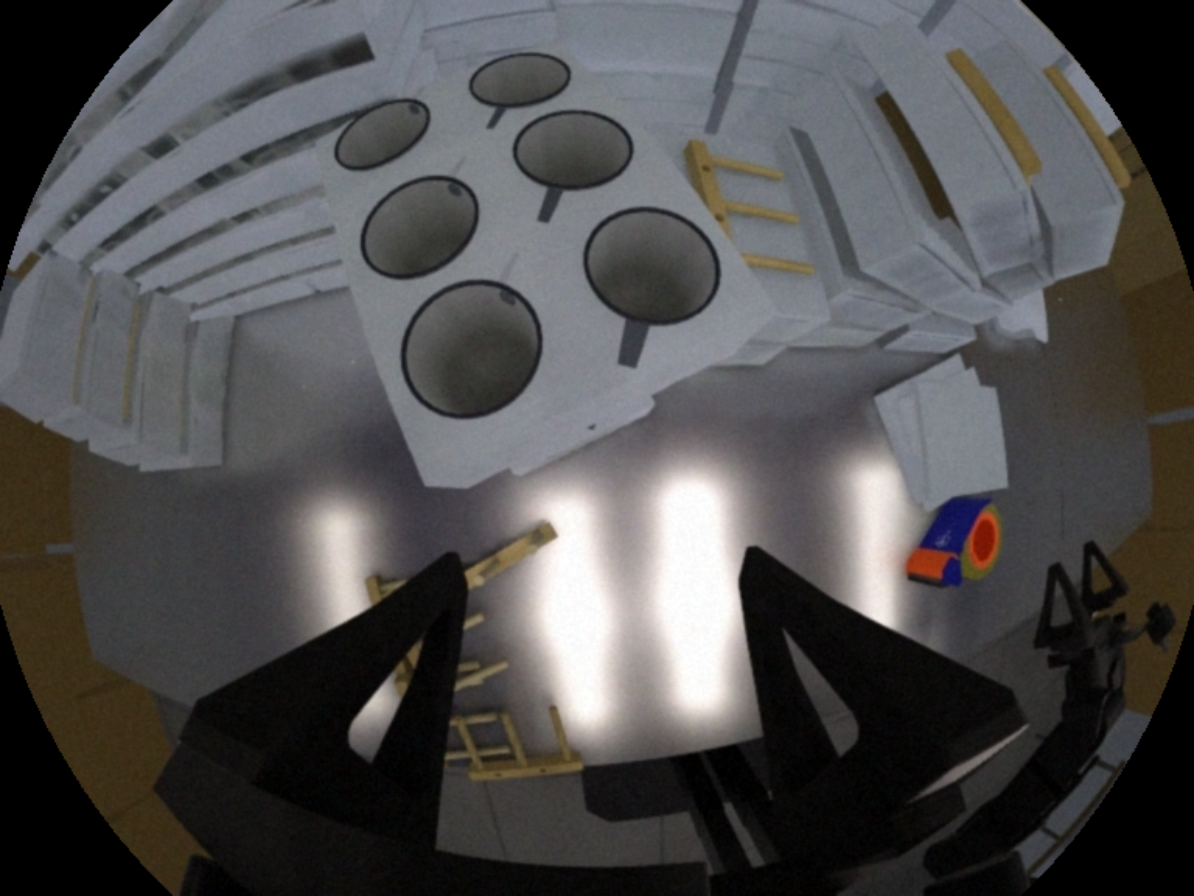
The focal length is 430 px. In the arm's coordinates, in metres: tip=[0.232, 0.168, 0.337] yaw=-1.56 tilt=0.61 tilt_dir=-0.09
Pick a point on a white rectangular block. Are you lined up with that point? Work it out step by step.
White rectangular block: pixel (952, 128)
Spot straight below the gripper: (583, 508)
Error right in the image ~ 0.255 m
Error up in the image ~ 0.255 m
Image right, in the arm's axes = (cos(yaw), sin(yaw)) = (cos(-1.56), sin(-1.56)) = (0.011, -1.000)
Image up, in the arm's axes = (-sin(yaw), cos(yaw)) = (1.000, 0.011)
Move = error right * image right + error up * image up = 0.255 * (0.011, -1.000) + 0.255 * (1.000, 0.011) = (0.258, -0.252) m
Goal = tip + move = (0.232, 0.168) + (0.258, -0.252) = (0.490, -0.084) m
Length of the move = sqrt(0.258**2 + (-0.252)**2) = 0.361 m
Lined up (within 0.02 m)? 0.361 >= 0.02, so no
